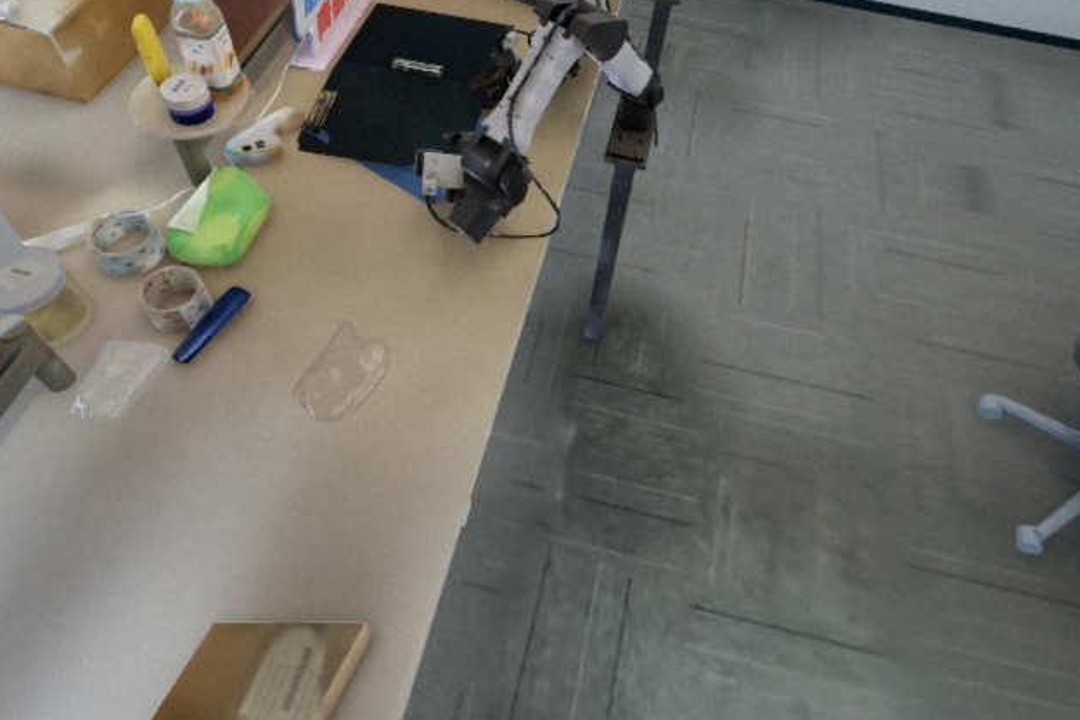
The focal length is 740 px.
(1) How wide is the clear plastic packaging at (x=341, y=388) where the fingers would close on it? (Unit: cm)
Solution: 9.8 centimeters
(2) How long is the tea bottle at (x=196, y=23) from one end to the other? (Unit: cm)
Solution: 15.0 centimeters
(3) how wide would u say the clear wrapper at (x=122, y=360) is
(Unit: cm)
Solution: 7.5 centimeters
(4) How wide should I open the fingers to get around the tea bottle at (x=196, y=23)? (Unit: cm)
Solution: 7.3 centimeters
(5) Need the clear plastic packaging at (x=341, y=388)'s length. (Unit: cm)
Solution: 13.7 centimeters
